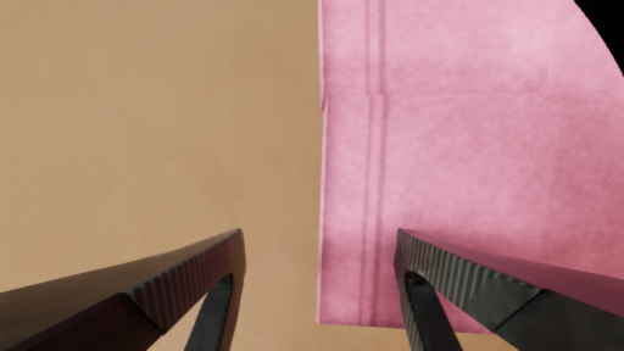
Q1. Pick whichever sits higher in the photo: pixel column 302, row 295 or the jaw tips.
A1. The jaw tips

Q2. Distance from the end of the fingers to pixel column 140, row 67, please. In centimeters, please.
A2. 29.6 centimeters

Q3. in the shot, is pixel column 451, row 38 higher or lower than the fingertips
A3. Higher

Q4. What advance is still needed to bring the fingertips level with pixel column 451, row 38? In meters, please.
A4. 0.019 meters

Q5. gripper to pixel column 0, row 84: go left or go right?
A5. Left

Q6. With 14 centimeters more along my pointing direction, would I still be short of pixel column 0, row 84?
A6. Yes

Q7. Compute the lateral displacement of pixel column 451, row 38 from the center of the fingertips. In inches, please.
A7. 1.5 inches to the right

